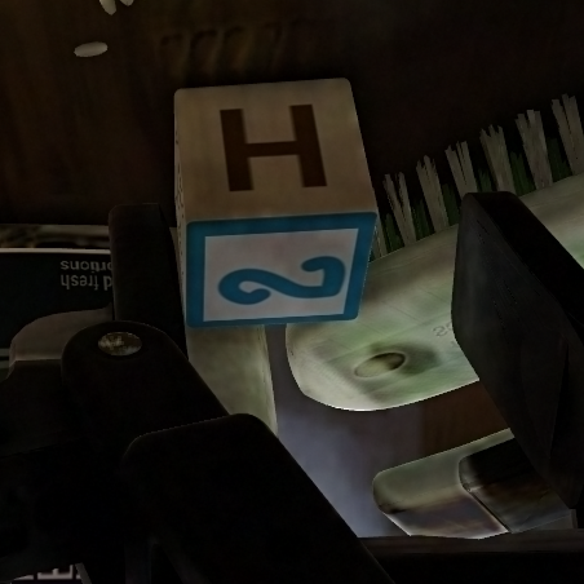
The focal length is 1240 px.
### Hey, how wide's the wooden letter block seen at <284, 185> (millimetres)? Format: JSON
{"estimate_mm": 33}

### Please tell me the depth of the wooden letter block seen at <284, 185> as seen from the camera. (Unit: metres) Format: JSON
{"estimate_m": 0.196}

